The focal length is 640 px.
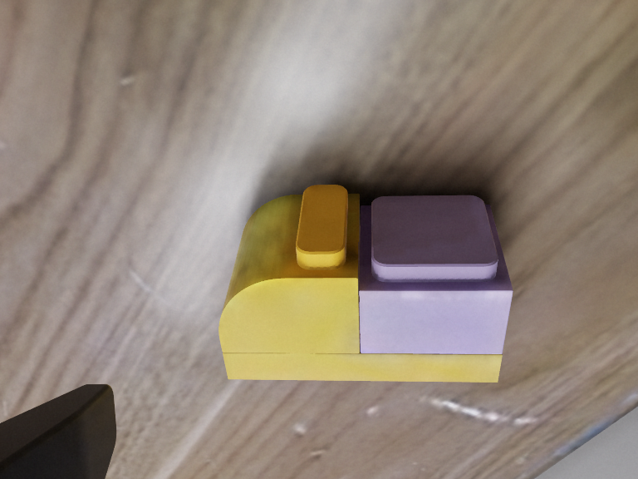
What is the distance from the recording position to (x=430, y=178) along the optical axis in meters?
0.154

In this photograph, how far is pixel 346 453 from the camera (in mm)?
224

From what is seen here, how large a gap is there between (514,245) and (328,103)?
62mm

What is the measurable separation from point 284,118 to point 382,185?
0.029 meters

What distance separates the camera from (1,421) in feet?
0.739

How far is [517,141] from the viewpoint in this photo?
0.147 meters

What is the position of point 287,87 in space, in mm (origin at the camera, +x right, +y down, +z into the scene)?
(-7, -34, 142)

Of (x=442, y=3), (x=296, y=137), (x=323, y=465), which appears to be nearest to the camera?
(x=442, y=3)

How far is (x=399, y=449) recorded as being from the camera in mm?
221

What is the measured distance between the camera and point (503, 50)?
134 mm

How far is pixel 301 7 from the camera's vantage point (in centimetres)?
13.2

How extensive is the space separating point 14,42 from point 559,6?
0.116 metres

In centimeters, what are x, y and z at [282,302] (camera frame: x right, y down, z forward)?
(-0.8, 1.4, 13.8)

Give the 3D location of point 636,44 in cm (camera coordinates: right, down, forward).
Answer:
(6.6, -4.0, 13.2)

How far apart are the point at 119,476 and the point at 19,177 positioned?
0.434ft

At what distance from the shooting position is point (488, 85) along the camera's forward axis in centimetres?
13.9

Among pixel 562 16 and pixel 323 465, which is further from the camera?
pixel 323 465

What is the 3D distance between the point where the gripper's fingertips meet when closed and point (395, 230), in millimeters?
49

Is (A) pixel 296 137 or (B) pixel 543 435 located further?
(B) pixel 543 435

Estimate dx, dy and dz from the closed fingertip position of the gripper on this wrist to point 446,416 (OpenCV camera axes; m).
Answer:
(0.032, 0.029, 0.103)

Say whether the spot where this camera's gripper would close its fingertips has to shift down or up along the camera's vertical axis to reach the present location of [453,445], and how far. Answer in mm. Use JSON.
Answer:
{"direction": "down", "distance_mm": 41}

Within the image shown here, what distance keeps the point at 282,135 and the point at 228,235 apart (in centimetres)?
3.4

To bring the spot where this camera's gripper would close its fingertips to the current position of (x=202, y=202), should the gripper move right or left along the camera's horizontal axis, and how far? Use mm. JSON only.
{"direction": "left", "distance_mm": 40}

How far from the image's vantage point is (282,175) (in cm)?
15.6

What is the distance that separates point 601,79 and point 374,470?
0.508ft

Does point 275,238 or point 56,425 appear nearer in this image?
point 56,425

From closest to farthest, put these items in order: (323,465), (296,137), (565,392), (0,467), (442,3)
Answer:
(0,467) < (442,3) < (296,137) < (565,392) < (323,465)
